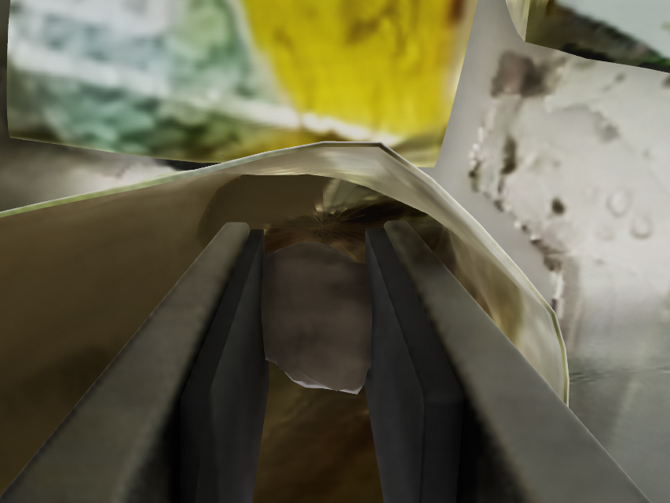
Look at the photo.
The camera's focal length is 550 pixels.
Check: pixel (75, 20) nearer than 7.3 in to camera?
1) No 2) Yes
2) Yes
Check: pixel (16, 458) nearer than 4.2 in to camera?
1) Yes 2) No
1) Yes
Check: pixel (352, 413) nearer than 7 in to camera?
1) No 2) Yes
2) Yes
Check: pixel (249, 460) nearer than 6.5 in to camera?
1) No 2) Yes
2) Yes
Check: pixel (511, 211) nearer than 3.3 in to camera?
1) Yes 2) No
2) No
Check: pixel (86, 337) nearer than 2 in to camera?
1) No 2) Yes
1) No
